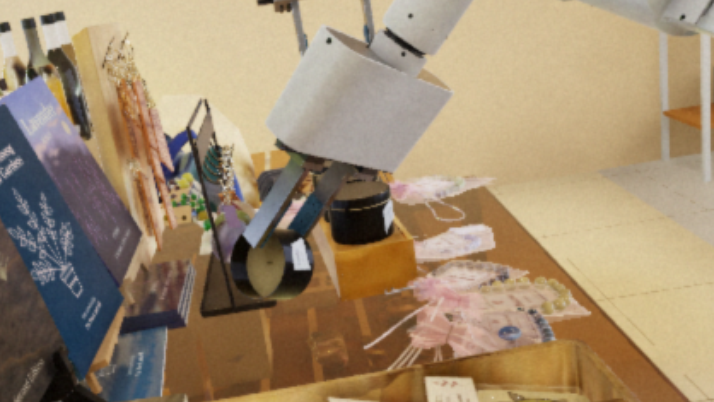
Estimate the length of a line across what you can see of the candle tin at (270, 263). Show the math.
Real size ≈ 7.7 cm
Opposite edges: (230, 263), (314, 263)
Apparent size = 314 - 230 = 84 px
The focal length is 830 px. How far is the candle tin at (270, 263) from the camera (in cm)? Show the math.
Depth = focal length * real size / apparent size = 830 * 7.7 / 84 = 76.1 cm
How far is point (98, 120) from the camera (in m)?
0.926
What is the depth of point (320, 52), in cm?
61.1
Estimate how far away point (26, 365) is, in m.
0.560
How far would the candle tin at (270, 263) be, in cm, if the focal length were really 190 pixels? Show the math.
Depth = focal length * real size / apparent size = 190 * 7.7 / 84 = 17.4 cm
